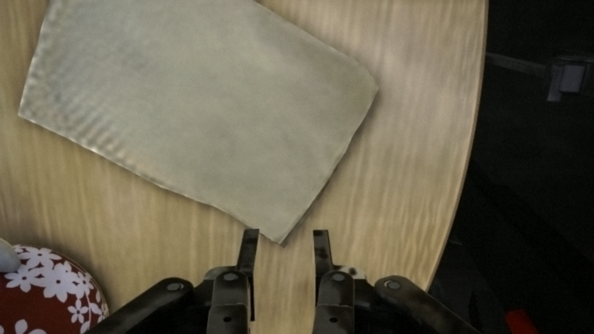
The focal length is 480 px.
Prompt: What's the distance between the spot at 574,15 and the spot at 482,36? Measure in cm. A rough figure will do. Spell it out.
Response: eighty-three centimetres

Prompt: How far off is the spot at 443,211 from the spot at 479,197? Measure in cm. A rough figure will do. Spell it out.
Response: thirty centimetres

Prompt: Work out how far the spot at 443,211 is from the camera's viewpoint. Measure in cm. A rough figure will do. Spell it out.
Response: twenty-seven centimetres

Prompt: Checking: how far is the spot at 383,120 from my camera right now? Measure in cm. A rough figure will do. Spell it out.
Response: twenty-six centimetres

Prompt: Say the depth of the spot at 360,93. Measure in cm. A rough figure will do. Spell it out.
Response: twenty-four centimetres

